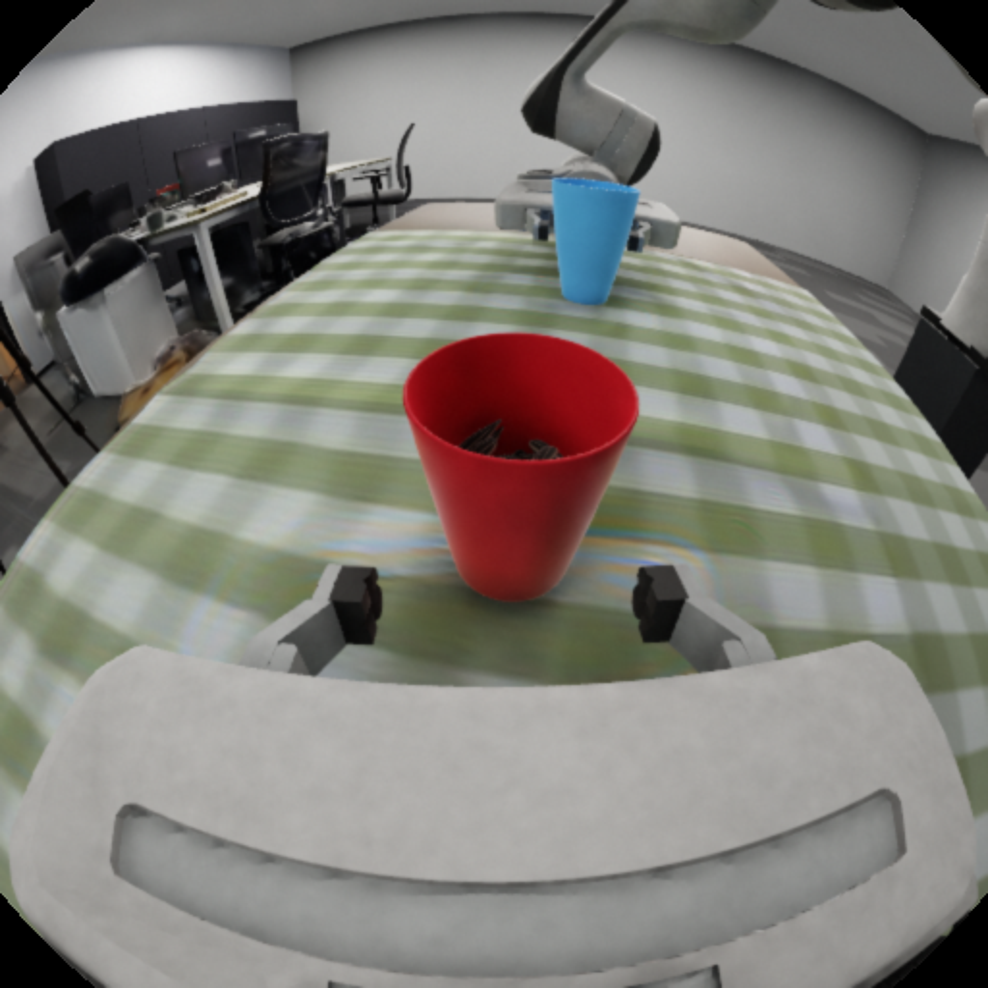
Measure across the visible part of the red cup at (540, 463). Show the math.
Physical span: about 8.1 cm
Edge pixels: (497, 334), (573, 559)
Span in pixels = sqrt((573 - 497)^2 + (559 - 334)^2) = 237 px
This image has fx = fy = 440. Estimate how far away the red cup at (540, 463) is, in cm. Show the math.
Depth = focal length * physical span / span in pixels = 440 * 8.1 / 237 = 15.0 cm
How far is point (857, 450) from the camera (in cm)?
23.5
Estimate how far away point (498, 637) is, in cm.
15.4
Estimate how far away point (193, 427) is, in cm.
24.3
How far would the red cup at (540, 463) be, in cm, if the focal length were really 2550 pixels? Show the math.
Depth = focal length * physical span / span in pixels = 2550 * 8.1 / 237 = 87.2 cm
